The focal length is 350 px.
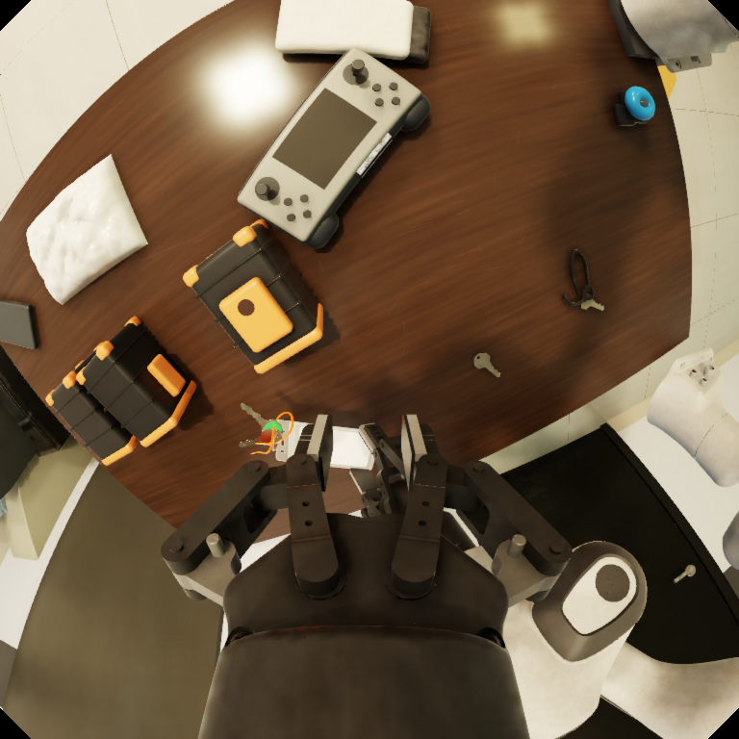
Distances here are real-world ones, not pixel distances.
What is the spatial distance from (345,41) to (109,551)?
124.5 centimetres

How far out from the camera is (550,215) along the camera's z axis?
35.6cm

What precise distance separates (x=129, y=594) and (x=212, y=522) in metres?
0.88

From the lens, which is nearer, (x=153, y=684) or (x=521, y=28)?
(x=521, y=28)

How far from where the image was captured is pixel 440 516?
10.2cm

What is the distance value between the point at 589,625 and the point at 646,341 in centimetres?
51.6

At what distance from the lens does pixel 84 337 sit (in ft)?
1.19

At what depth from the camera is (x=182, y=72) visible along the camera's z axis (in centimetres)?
23.0

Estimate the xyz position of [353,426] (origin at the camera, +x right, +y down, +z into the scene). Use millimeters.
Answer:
(-23, 81, 485)

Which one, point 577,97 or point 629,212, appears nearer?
point 577,97

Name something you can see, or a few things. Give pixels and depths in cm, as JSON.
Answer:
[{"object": "white puffy square", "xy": [82, 216], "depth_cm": 26.0}, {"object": "blue ring", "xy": [624, 113], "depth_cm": 26.9}]

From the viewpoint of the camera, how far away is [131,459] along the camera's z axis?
0.48 m

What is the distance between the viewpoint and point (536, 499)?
149.9cm

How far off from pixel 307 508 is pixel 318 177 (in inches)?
11.27

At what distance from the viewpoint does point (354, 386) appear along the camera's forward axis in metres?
0.45

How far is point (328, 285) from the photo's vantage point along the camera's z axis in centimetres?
37.8

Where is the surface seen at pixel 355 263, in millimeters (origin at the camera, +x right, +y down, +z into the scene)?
(-15, -117, 369)

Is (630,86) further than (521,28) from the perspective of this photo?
Yes
